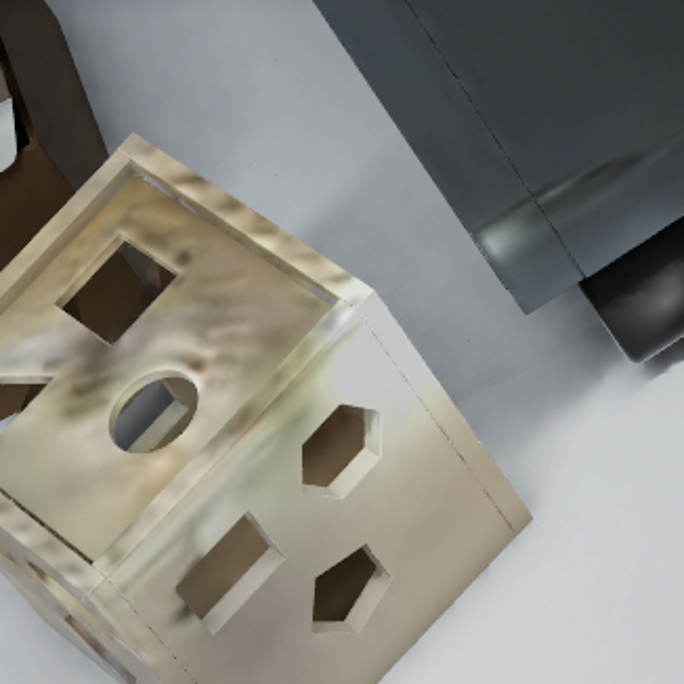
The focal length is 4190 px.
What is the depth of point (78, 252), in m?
1.49
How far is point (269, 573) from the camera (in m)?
1.44
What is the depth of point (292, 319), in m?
1.42
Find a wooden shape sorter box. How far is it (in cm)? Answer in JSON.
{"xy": [286, 586], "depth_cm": 144.7}
